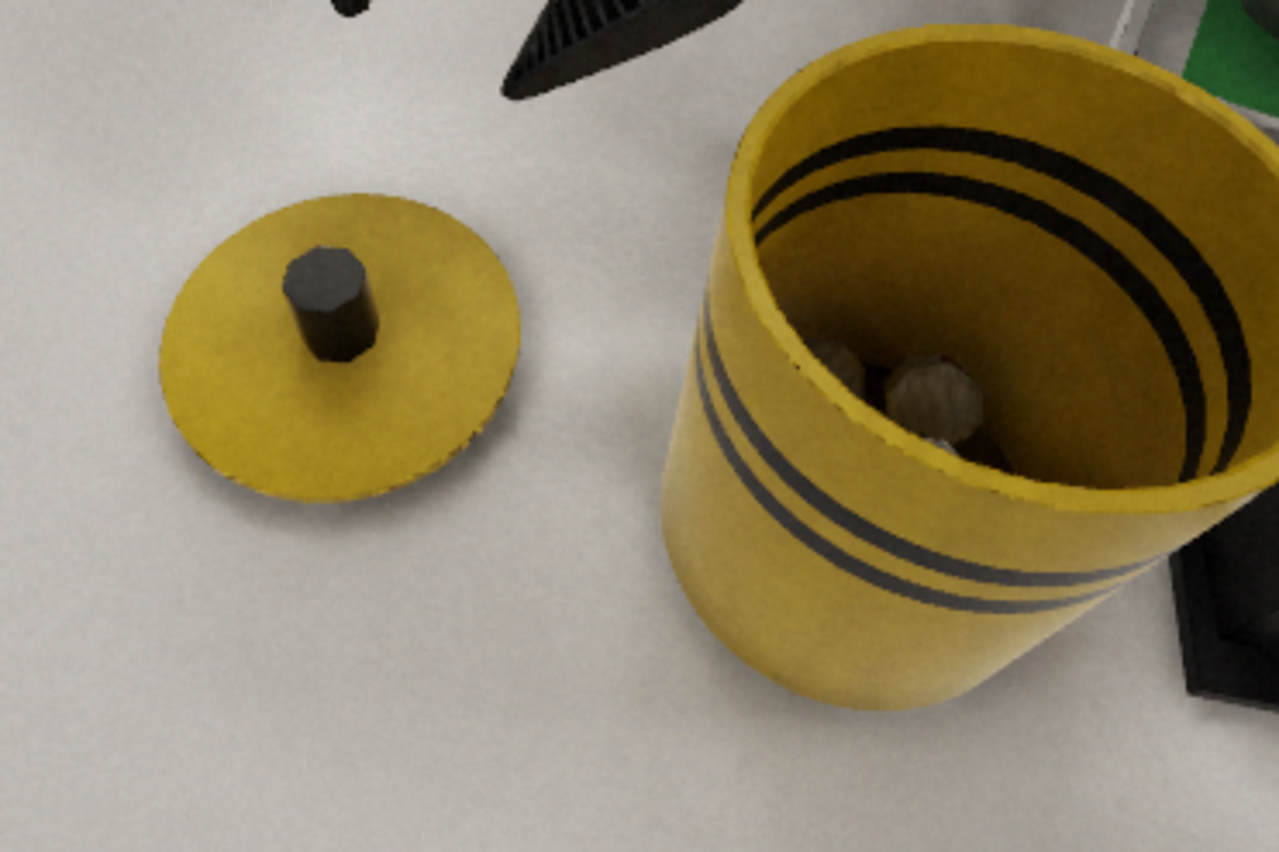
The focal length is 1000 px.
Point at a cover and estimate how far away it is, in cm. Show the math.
Pixel: (284, 394)
Endpoints: (159, 348), (519, 348)
Apparent size = 519 - 159 = 360 px
Real size ≈ 8.8 cm
Distance = focal length · real size / apparent size = 1000 · 8.8 / 360 = 24.4 cm
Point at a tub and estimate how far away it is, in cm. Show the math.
Pixel: (1153, 363)
Endpoints: (662, 530), (1257, 127)
Apparent size = √((1257 - 662)² + (530 - 127)²) = 719 px
Real size ≈ 11.9 cm
Distance = focal length · real size / apparent size = 1000 · 11.9 / 719 = 16.6 cm
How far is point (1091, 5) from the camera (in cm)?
31.7
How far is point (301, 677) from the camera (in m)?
0.208
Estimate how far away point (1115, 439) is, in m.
0.186
